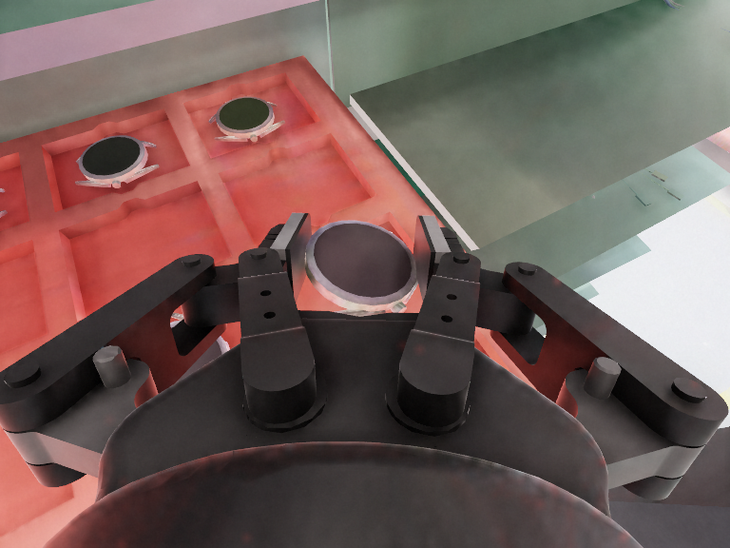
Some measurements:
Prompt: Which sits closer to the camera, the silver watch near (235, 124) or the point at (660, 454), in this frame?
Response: point at (660, 454)

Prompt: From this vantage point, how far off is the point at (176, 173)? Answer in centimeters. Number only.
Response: 26.9

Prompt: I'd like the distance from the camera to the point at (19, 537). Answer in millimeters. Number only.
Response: 162

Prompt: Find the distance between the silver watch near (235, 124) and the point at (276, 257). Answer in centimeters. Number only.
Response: 22.8

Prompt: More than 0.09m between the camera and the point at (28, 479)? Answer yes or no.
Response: yes

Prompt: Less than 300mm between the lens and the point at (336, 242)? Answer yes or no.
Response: yes

